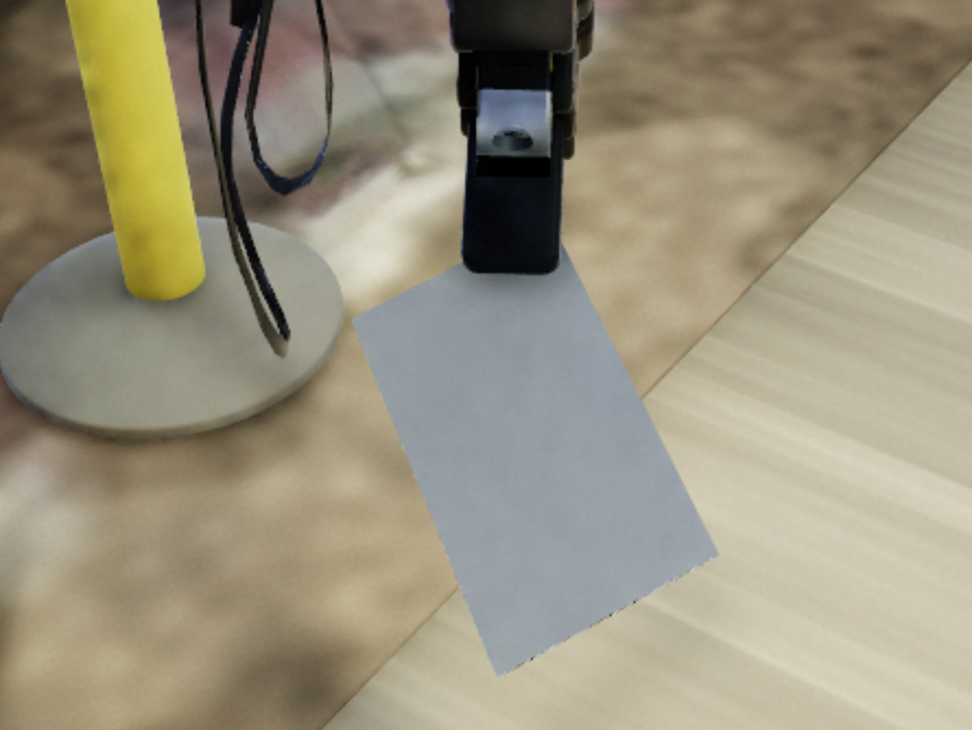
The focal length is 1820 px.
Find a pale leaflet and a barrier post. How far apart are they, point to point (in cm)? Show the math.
Pale leaflet: pixel (470, 401), depth ≈ 40.0 cm
Barrier post: pixel (169, 315), depth ≈ 180.7 cm
Offset in the image plane ≈ 40.0 cm
Depth offset = 180.7 − 40.0 = 140.7 cm
Distance = √(offset in the image plane² + depth offset²) = √(40.0² + 140.7²) = 146.3 cm
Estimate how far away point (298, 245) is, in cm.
196.2
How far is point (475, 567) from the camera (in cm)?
38.5
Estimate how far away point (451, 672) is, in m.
1.52
